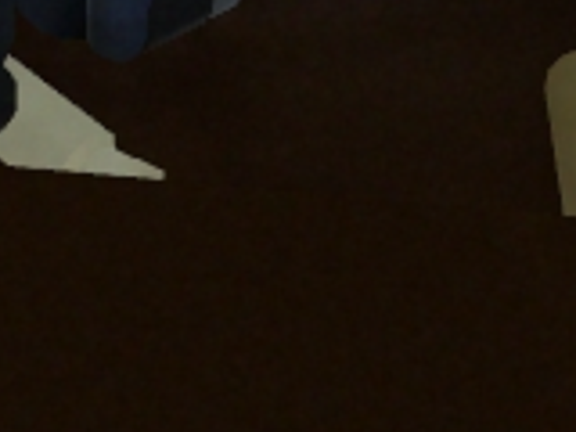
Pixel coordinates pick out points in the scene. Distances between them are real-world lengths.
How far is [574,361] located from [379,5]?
87mm

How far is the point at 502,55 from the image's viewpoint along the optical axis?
29.1cm

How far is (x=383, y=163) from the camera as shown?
0.273 meters

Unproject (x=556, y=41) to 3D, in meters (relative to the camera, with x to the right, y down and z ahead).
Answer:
(0.028, -0.018, 0.294)

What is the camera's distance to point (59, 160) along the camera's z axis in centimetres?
25.5

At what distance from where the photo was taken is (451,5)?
298mm

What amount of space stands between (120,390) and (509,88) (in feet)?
0.268

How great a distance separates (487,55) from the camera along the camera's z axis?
29.1 cm

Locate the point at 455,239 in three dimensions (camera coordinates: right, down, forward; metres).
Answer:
(0.012, 0.002, 0.209)

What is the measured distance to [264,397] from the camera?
0.218 m

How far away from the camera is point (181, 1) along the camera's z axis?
0.863 ft

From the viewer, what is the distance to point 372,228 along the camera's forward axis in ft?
0.683

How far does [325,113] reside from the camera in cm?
27.9

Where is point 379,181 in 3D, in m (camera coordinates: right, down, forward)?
(0.009, -0.003, 0.271)
